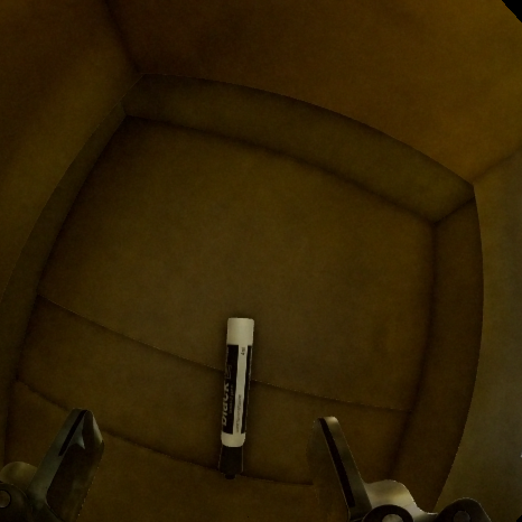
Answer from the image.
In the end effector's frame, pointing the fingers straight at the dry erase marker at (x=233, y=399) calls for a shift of 0.5 in right and 2.2 in down.
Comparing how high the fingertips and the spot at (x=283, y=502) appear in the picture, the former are higher.
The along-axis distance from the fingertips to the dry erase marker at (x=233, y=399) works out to 2.7 in.
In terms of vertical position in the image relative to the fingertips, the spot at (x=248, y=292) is further up.
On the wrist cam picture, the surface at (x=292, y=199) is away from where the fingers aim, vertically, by 2.8 in up.
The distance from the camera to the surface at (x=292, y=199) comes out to 8.7 in.
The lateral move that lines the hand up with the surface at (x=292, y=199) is 2.6 in right.
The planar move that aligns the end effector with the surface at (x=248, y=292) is 1.0 in right and 0.1 in up.
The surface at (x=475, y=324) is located 8.2 in from the end effector's fingertips.
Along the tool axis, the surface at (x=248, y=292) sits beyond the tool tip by 4.8 in.
